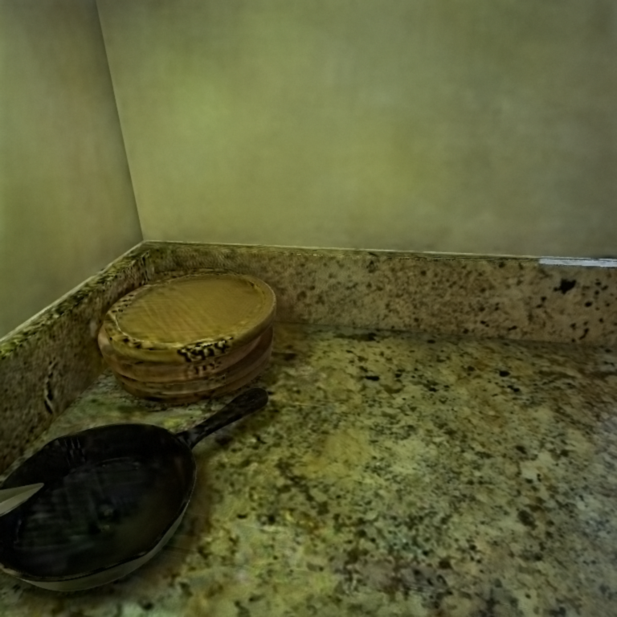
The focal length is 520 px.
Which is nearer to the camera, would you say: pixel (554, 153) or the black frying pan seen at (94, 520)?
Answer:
The black frying pan seen at (94, 520)
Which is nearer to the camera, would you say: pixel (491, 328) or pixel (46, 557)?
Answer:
Pixel (46, 557)
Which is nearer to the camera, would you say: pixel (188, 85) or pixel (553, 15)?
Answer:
Pixel (553, 15)
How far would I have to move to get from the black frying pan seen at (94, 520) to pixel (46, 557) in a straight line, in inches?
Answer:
About 1.6 inches
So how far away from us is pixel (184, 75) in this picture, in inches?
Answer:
About 24.0 inches
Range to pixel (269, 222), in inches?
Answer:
About 26.4 inches
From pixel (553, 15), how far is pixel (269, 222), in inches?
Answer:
About 14.7 inches
